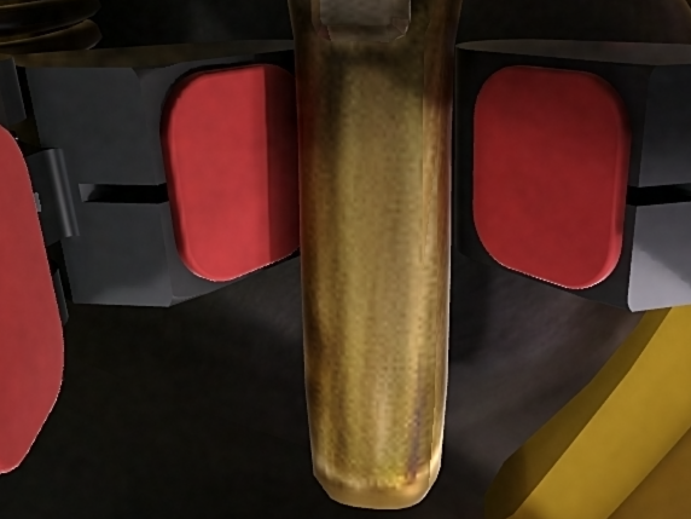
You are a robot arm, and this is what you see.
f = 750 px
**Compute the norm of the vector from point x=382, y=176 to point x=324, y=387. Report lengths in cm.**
approximately 4.0 centimetres

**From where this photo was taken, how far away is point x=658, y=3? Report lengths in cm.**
approximately 16.2 centimetres

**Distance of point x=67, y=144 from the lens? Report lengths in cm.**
approximately 12.0 centimetres

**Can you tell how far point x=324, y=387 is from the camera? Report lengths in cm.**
approximately 13.4 centimetres

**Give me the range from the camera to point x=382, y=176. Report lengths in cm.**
approximately 12.0 centimetres

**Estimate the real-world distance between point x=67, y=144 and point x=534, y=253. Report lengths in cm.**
approximately 7.5 centimetres

